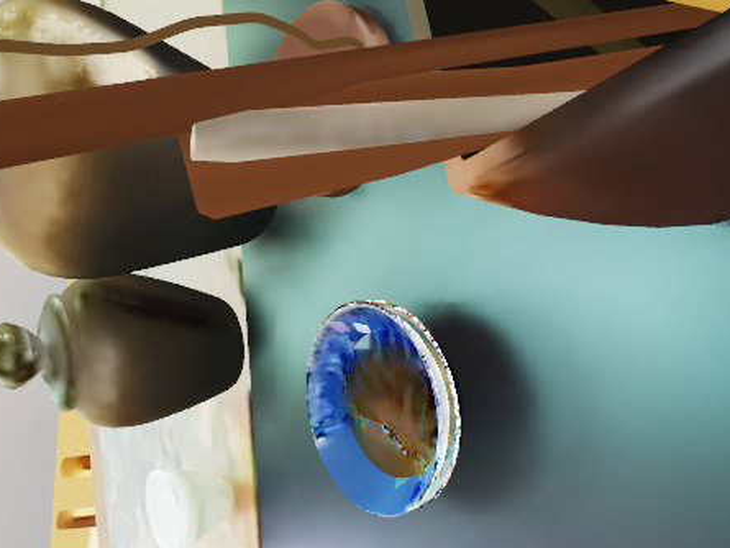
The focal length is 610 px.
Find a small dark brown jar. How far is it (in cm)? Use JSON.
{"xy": [173, 363], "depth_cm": 33.0}
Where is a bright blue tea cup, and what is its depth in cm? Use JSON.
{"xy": [363, 417], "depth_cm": 26.0}
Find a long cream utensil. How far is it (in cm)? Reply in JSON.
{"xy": [260, 135], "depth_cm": 7.4}
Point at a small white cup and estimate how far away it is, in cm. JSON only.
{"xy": [169, 540], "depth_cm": 39.4}
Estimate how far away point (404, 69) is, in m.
0.090
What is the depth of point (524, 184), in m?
0.101
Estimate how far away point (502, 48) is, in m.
0.097
